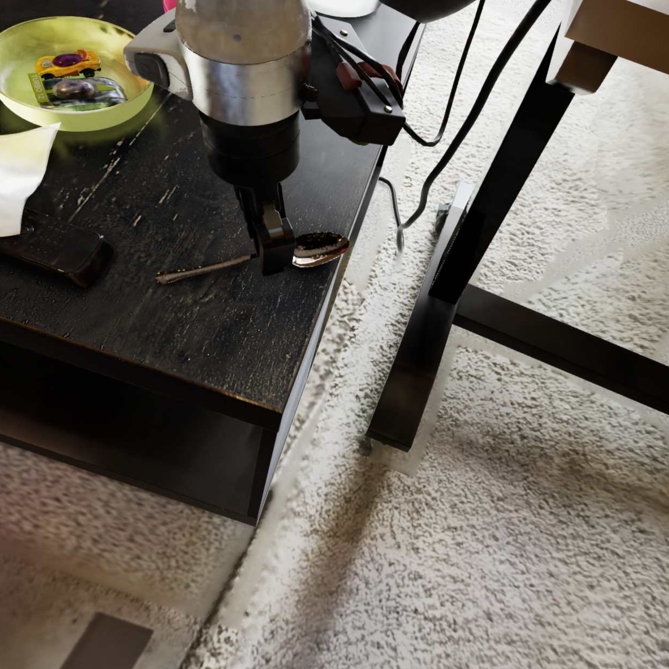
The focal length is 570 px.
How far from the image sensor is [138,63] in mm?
403

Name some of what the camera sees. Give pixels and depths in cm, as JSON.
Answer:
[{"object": "black remote", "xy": [43, 239], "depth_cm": 52.9}, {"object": "spoon", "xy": [319, 249], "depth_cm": 60.3}]

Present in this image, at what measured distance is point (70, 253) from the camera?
0.527 m

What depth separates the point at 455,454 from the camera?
94.5 centimetres

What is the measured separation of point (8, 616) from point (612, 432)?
0.973 meters

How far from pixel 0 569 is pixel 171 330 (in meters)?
0.468

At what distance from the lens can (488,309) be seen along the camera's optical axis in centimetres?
99.1

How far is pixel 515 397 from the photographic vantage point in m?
1.030

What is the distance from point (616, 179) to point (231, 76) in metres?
1.363

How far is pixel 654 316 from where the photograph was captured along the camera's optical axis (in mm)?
1207

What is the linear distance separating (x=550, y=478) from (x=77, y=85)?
0.883 m

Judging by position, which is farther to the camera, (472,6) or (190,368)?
(472,6)

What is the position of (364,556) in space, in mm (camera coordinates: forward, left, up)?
(828, -44, -322)

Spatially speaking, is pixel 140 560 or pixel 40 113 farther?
pixel 140 560

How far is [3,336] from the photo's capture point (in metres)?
0.527

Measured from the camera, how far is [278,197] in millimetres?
461

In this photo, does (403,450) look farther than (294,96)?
Yes

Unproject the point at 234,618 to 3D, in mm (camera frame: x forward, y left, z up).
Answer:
(754, 132, -375)
